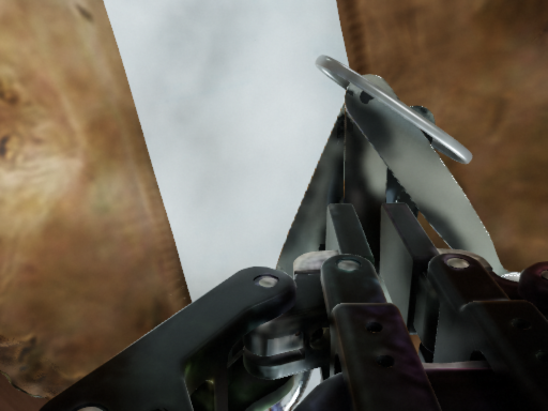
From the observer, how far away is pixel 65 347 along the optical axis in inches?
7.64

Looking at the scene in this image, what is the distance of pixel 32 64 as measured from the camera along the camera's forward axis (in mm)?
182

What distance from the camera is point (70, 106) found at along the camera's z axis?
19.2cm

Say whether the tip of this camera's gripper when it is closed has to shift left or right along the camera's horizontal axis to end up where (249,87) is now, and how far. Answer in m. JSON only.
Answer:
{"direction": "left", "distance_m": 0.035}

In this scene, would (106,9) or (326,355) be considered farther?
(106,9)

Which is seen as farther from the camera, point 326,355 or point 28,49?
point 28,49

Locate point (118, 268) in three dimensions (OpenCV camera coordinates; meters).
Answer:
(-0.057, 0.023, 0.211)

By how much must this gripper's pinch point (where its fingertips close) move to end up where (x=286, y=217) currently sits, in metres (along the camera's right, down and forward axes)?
(-0.022, -0.004, 0.055)

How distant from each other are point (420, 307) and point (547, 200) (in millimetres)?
100

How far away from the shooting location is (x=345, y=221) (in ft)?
0.506

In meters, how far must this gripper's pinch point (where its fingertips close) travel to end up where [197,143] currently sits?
0.075

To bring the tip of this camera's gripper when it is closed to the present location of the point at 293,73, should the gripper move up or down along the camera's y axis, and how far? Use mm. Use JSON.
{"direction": "up", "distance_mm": 57}

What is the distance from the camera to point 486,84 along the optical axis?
0.202 m

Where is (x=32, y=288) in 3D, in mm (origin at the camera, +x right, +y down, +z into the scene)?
(-82, 28, 195)

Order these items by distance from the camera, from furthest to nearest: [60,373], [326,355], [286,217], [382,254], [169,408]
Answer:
[286,217], [60,373], [382,254], [326,355], [169,408]

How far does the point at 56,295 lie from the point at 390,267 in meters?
0.115

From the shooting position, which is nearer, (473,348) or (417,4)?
(473,348)

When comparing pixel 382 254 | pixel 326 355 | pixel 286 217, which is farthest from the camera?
pixel 286 217

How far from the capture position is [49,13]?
17.8 cm

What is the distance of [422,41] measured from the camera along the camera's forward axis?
0.206 meters

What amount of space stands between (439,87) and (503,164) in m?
0.037

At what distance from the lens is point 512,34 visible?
189 millimetres

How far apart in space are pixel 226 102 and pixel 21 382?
0.118m

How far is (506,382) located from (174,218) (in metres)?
0.151

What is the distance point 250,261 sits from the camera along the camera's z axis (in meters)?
0.226

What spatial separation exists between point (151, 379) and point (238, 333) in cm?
2.1

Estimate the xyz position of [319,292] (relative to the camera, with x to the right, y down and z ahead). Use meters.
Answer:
(0.010, 0.019, 0.125)
